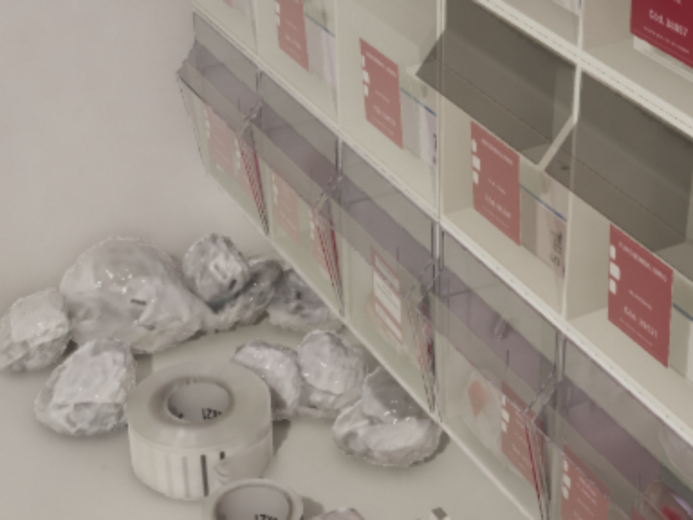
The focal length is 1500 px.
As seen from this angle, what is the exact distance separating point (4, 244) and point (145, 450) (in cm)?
41.4

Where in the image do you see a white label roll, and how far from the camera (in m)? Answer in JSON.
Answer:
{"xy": [195, 441], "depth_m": 1.633}

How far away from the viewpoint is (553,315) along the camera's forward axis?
1.242 metres

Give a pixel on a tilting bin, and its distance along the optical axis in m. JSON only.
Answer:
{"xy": [307, 167], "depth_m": 1.611}

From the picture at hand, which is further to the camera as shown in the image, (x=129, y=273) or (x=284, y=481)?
(x=129, y=273)

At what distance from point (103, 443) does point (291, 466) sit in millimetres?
226

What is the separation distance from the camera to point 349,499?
1662 mm

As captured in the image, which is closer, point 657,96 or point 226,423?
point 657,96

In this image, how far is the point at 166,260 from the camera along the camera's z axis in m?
1.914

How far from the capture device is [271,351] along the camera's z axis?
5.793ft

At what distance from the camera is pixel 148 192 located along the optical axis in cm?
199.0

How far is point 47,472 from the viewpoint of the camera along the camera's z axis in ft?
5.634

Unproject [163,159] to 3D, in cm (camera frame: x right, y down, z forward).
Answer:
(-24.0, -13.1, 197.7)

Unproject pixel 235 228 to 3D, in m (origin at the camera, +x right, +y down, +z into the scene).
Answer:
(-0.153, -0.044, 2.081)

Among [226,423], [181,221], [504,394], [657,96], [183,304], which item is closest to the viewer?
[657,96]

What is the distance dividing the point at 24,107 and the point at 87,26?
12.6 centimetres

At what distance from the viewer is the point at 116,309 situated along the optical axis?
1.865 meters

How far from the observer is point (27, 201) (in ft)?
6.279

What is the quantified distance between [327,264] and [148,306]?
0.338 m
